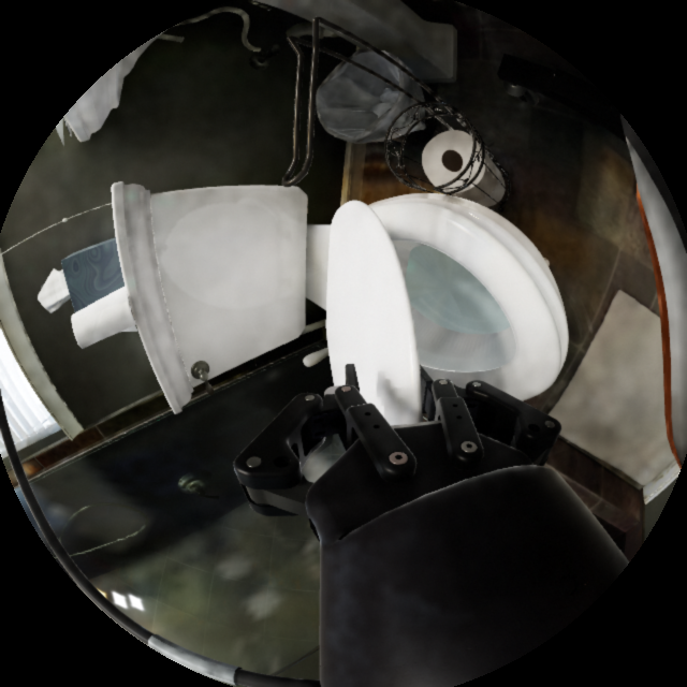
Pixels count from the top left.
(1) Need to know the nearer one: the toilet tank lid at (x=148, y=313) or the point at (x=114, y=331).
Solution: The point at (x=114, y=331)
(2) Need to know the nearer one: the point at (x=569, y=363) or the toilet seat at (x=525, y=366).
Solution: The toilet seat at (x=525, y=366)
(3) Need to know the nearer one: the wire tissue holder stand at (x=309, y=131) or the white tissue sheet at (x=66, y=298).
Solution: The wire tissue holder stand
